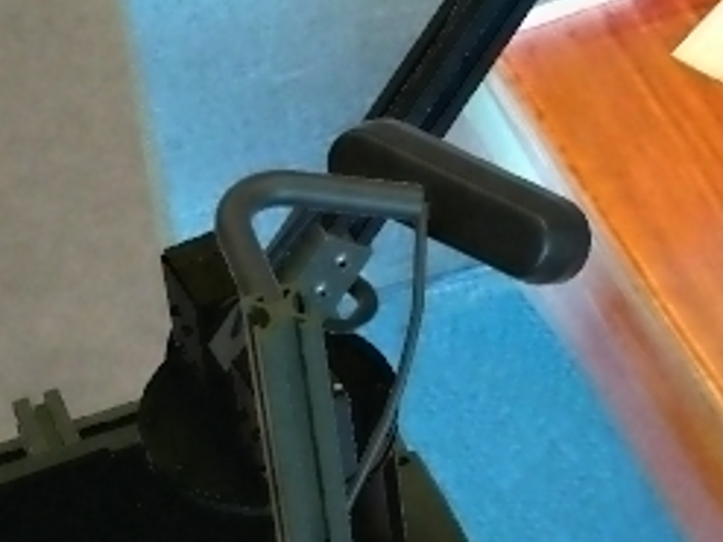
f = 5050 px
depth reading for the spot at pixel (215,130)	2.38 metres
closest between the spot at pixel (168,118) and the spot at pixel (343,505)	The spot at pixel (343,505)
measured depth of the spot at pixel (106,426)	2.09 metres
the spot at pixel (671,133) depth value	2.16 metres
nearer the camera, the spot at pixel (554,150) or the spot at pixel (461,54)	The spot at pixel (461,54)
